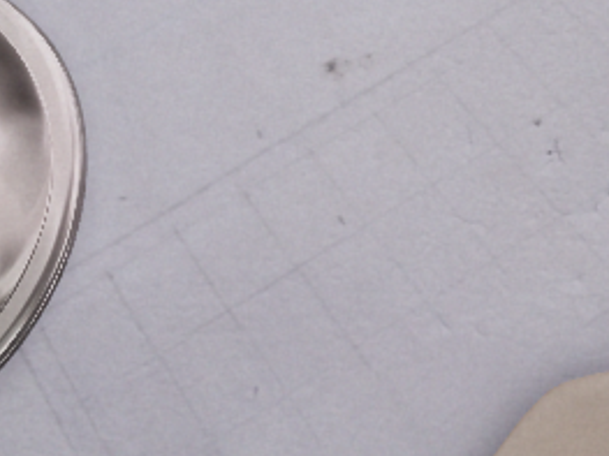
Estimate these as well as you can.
What distance is the point at x=390, y=267 from the camera at? Use millimeters. Just the number.

250

the point at x=89, y=184 further than 400 mm from cam

no

Less than 100 mm from the camera: is that where the point at x=24, y=93 is?

no

depth from camera for the point at x=137, y=160
Use millimeters. Just the number.

262

Tell me the distance from the viewpoint to the point at x=19, y=431. Use millimeters. Just the number.

232

How far off is the point at x=72, y=302 from whoever took this picture? Use millimeters. Just the number.

245

